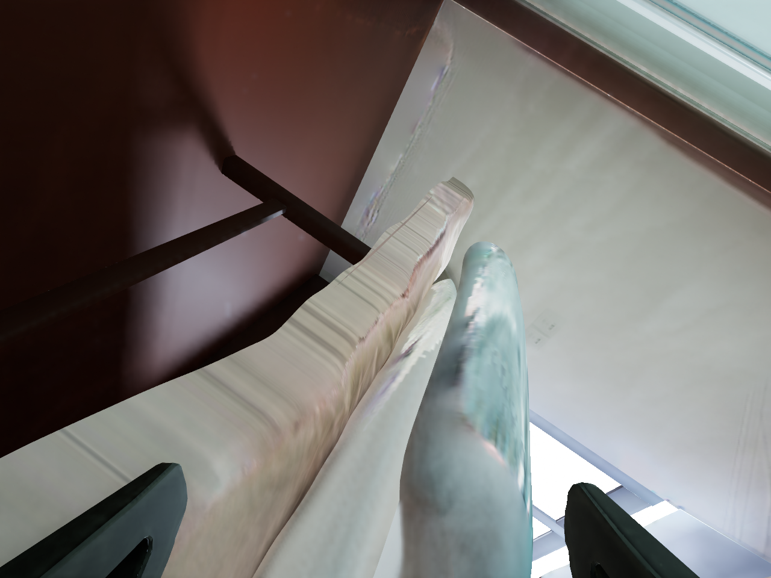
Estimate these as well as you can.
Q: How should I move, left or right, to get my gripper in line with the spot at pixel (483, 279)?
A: right
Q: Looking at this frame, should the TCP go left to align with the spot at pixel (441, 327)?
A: no
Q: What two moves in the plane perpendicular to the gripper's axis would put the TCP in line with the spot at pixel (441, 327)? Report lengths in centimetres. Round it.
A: 5 centimetres to the right, 12 centimetres down
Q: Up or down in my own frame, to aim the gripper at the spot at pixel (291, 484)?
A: down
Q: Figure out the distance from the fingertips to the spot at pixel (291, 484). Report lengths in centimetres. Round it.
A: 14 centimetres
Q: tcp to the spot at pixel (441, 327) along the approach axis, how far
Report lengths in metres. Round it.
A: 0.29 metres
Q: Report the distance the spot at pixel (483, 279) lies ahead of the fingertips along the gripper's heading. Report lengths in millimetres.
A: 184 millimetres
